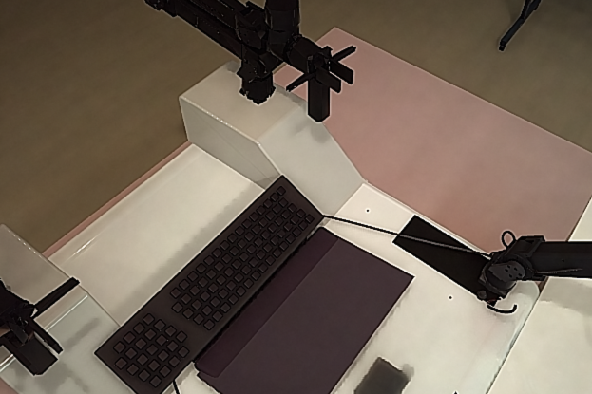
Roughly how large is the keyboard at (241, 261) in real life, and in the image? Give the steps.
Actual span ≈ 43.5 cm
Edges: (121, 379), (306, 198)
Span in the image = √((306 - 121)² + (379 - 198)²) = 259 px
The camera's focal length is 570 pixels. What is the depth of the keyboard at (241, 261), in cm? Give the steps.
Distance = focal length · actual span / span in the image = 570 · 43.5 / 259 = 95.7 cm
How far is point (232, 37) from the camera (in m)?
1.103
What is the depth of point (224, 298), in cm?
97.9
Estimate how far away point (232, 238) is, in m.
1.016
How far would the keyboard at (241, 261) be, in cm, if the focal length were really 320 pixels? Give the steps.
Distance = focal length · actual span / span in the image = 320 · 43.5 / 259 = 53.7 cm
